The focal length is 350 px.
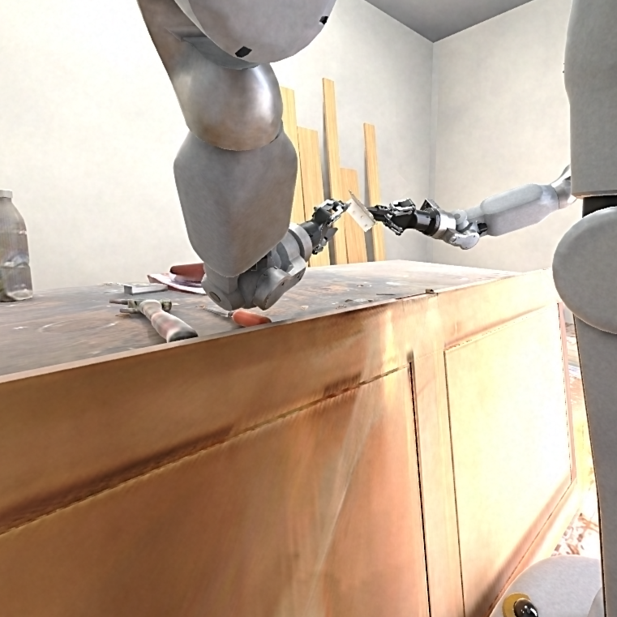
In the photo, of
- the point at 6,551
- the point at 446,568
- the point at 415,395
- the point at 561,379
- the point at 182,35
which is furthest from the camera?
the point at 561,379

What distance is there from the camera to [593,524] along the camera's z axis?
1.056 metres

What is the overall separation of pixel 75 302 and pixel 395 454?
698 millimetres

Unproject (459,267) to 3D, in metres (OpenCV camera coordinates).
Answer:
(0.650, -0.180, 1.356)

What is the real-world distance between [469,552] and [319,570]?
410 mm

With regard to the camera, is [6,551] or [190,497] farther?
[190,497]

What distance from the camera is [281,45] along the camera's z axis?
0.193 metres

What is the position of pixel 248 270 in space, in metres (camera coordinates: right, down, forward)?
(-0.061, -0.053, 0.455)

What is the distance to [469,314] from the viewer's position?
2.360 feet

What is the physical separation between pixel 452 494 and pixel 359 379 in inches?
14.13

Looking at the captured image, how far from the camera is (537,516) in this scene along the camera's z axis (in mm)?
933

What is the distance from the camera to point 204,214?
33.5cm

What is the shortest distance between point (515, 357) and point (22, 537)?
899 millimetres

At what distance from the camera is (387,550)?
60.9 centimetres

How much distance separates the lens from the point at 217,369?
440mm

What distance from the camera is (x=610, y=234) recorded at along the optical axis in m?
0.312

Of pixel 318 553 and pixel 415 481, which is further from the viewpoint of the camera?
pixel 415 481
